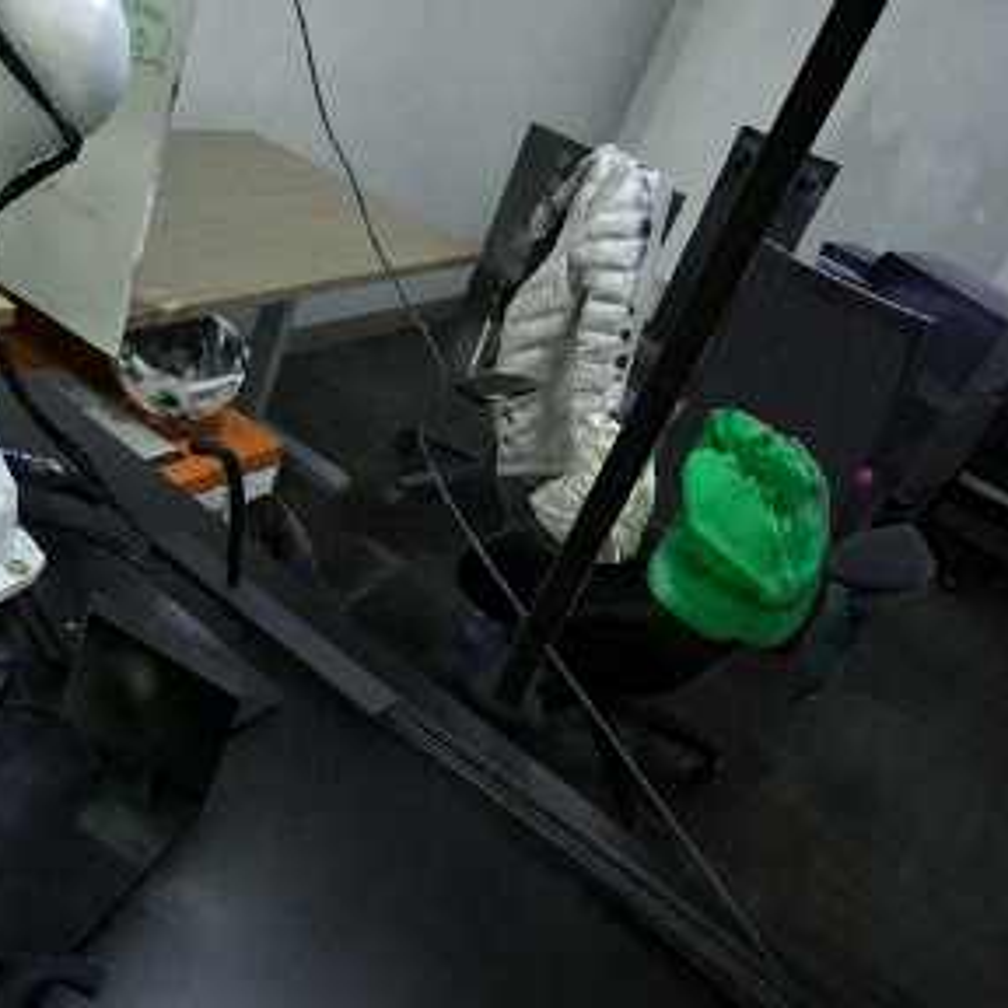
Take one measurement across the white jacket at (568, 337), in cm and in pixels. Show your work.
Physical span ≈ 72.6 cm
Edge pixels: (531, 475), (619, 150)
Span in the image = √((619 − 531)² + (475 − 150)²) = 337 px
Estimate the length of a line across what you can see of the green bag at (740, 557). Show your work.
Physical span ≈ 37.2 cm
Edge pixels: (711, 640), (783, 437)
Span in the image = √((783 − 711)² + (640 − 437)²) = 215 px
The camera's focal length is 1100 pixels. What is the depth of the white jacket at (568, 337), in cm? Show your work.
Depth = focal length × physical span / span in the image = 1100 × 72.6 / 337 = 237.0 cm
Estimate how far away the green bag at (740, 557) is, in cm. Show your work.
Depth = focal length × physical span / span in the image = 1100 × 37.2 / 215 = 190.3 cm
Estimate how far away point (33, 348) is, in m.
1.826
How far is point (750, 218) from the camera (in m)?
0.695
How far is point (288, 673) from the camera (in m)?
0.853
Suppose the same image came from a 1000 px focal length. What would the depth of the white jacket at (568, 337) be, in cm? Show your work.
Depth = focal length × physical span / span in the image = 1000 × 72.6 / 337 = 215.4 cm
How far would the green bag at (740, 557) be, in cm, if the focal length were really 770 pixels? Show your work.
Depth = focal length × physical span / span in the image = 770 × 37.2 / 215 = 133.2 cm
